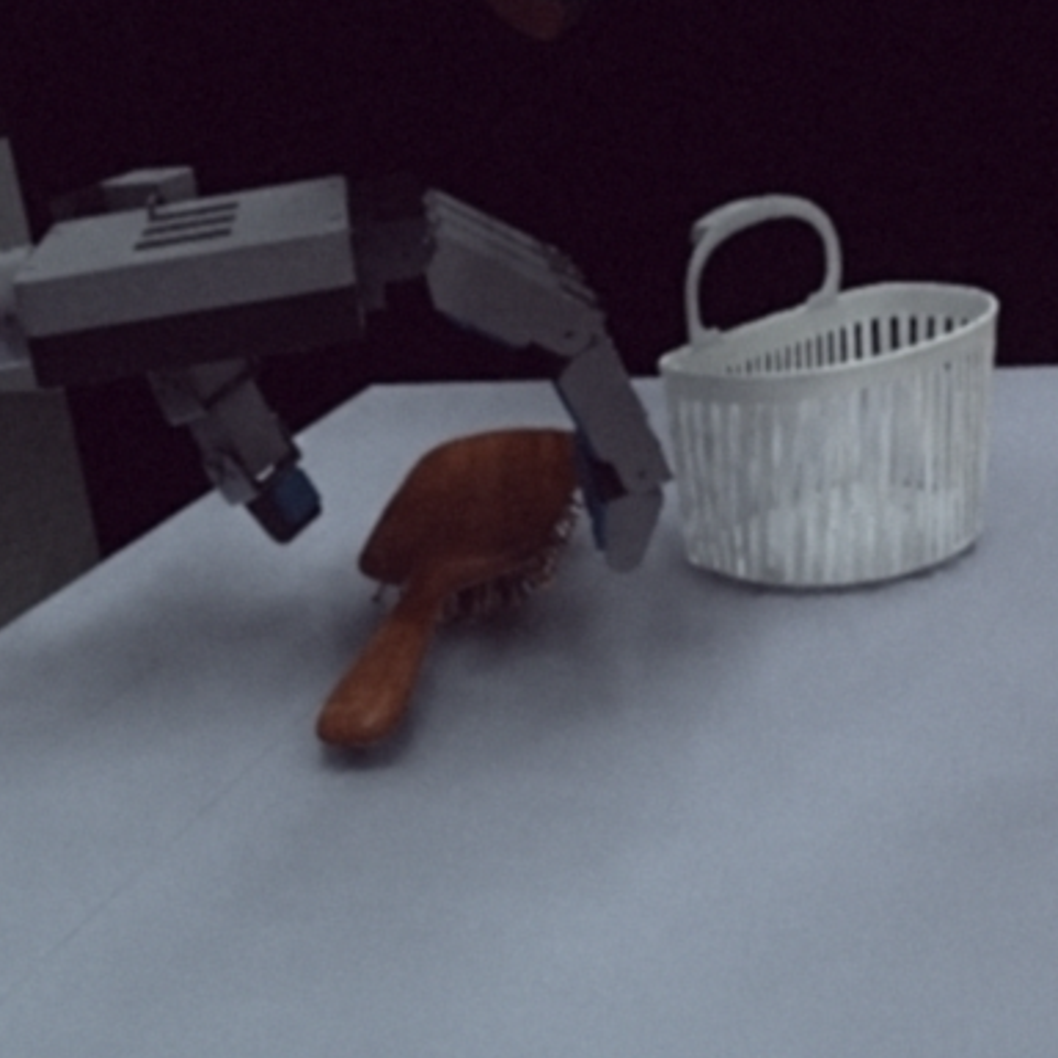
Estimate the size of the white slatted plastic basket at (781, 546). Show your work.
True span: about 12.6 cm
Opposite edges: (664, 383), (988, 404)
Span in pixels = sqrt((988 - 664)^2 + (404 - 383)^2) = 325 px
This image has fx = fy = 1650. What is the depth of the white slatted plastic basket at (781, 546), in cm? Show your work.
Depth = focal length * true span / span in pixels = 1650 * 12.6 / 325 = 64.0 cm
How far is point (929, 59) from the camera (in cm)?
164.0
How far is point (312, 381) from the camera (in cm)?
209.0
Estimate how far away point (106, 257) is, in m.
0.557
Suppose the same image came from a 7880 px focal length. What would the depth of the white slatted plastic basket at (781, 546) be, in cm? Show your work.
Depth = focal length * true span / span in pixels = 7880 * 12.6 / 325 = 305.5 cm
